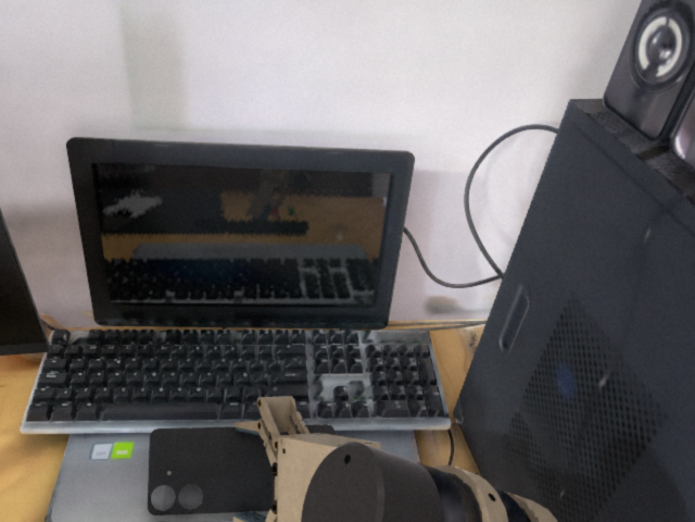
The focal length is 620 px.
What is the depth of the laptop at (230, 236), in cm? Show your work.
Real span ≈ 36.2 cm
Endpoints: (80, 230), (400, 243)
Span in the image = √((400 - 80)² + (243 - 230)²) = 320 px
Distance = focal length × real span / span in the image = 620 × 36.2 / 320 = 70.1 cm
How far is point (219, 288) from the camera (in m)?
0.736
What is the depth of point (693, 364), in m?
0.372
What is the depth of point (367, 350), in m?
0.716
